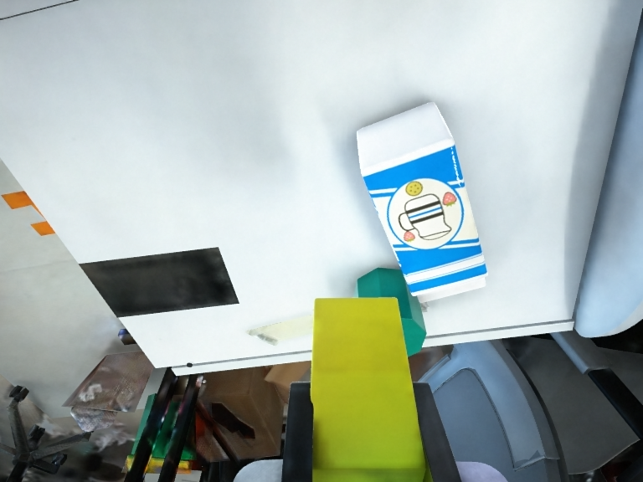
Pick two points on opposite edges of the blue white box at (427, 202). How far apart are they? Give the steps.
Physical size ≈ 3.8 cm
Opposite edges: (378, 215), (467, 192)
Size in pixels = √((467 − 378)² + (215 − 192)²) = 92 px
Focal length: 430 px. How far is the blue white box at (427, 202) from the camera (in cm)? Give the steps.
Depth = focal length × physical size / size in pixels = 430 × 3.8 / 92 = 17.8 cm
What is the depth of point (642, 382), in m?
0.855
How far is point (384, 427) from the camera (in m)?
0.114
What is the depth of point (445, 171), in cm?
17.3
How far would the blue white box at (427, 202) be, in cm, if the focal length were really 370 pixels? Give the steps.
Depth = focal length × physical size / size in pixels = 370 × 3.8 / 92 = 15.3 cm
